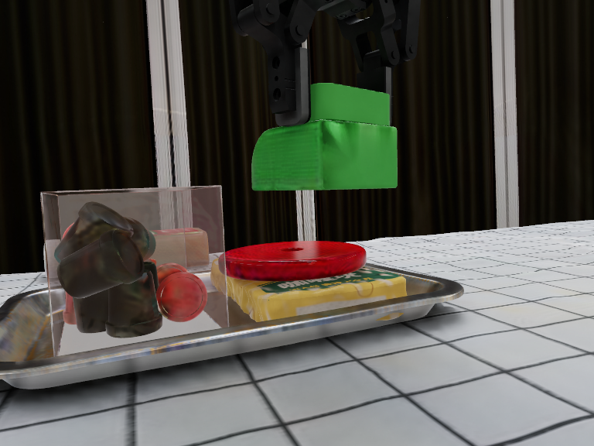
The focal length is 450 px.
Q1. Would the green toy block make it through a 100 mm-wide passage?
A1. Yes

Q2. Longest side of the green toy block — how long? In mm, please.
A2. 80

